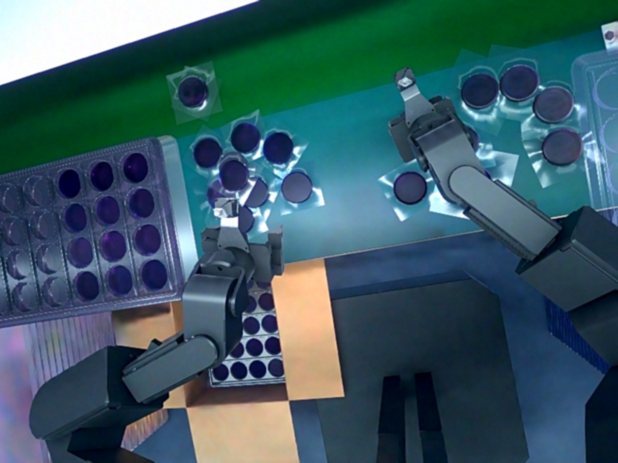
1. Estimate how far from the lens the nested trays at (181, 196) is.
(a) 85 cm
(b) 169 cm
(a)
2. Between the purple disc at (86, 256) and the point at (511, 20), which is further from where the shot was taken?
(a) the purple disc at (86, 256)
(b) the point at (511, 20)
(a)
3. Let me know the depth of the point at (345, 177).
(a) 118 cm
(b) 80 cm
(b)
